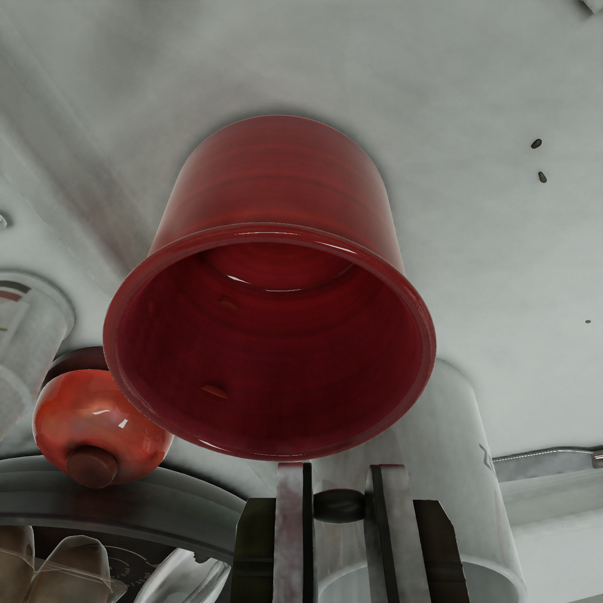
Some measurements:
camera-to-red cup located at (256, 219) distance (inches)	6
pixel (479, 97) depth value (inches)	8
lens-to-red handled knife located at (536, 468) distance (inches)	13
pixel (463, 57) depth (inches)	8
pixel (260, 92) depth (inches)	8
range to pixel (238, 513) (inches)	13
sensor-to-pixel (436, 78) distance (inches)	8
more distant: pixel (483, 460) or pixel (177, 75)	pixel (483, 460)
